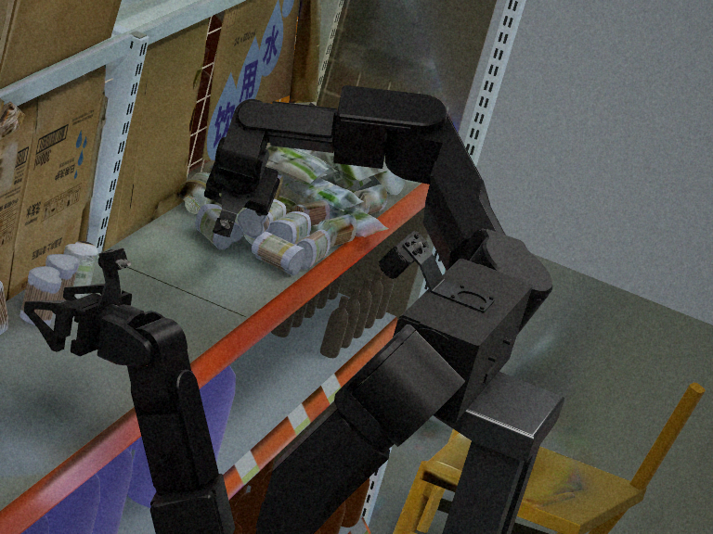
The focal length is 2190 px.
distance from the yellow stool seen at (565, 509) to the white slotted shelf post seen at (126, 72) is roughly 160 centimeters
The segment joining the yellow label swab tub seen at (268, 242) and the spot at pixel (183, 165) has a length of 24 centimeters.
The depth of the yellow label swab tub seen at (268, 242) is 360 centimeters.
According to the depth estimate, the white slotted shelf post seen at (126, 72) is 335 centimeters from the camera.
